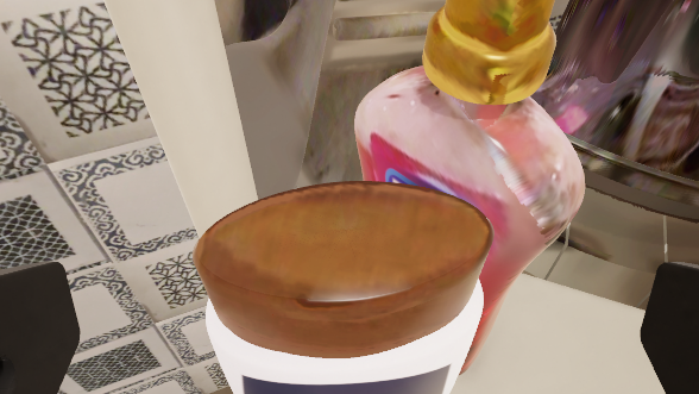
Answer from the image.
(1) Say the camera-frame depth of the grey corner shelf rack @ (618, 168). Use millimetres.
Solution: That's 412mm.
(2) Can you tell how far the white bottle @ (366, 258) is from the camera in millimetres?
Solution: 111mm.
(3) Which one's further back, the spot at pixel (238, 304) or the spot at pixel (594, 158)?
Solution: I think the spot at pixel (594, 158).
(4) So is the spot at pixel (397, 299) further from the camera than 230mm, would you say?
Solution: no
